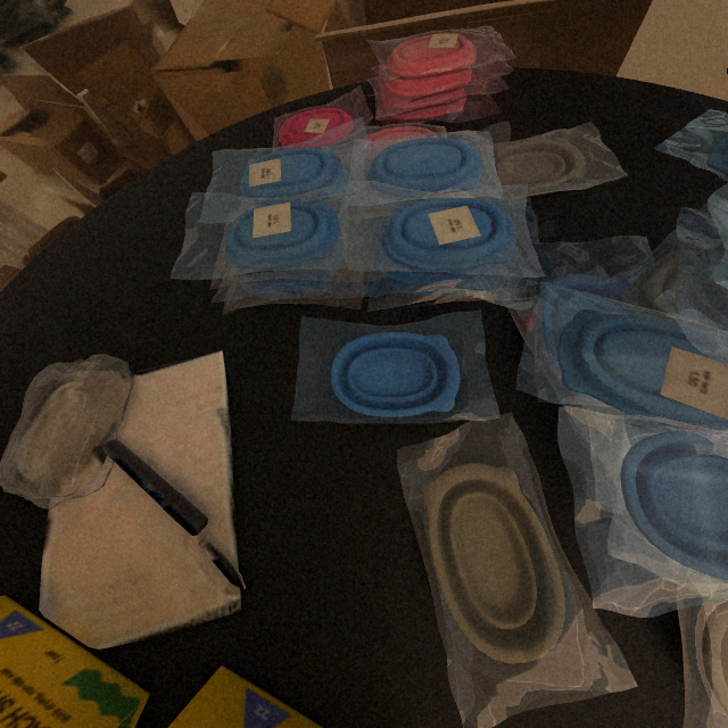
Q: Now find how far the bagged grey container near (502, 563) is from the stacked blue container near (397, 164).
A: Between the stacked blue container near (397, 164) and the bagged grey container near (502, 563), the distance is 0.426 m.
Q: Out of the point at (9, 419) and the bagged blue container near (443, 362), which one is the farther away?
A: In terms of distance to the camera, between the point at (9, 419) and the bagged blue container near (443, 362) the larger belongs to the point at (9, 419).
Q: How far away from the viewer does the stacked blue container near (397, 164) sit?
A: The camera sees the stacked blue container near (397, 164) at a depth of 0.318 m.
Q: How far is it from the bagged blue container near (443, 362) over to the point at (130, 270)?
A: The bagged blue container near (443, 362) and the point at (130, 270) sit about 0.485 m from each other.
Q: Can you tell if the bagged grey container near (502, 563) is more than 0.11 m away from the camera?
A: Yes.
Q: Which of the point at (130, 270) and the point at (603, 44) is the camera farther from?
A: Out of the point at (130, 270) and the point at (603, 44), the one further from the camera is the point at (603, 44).
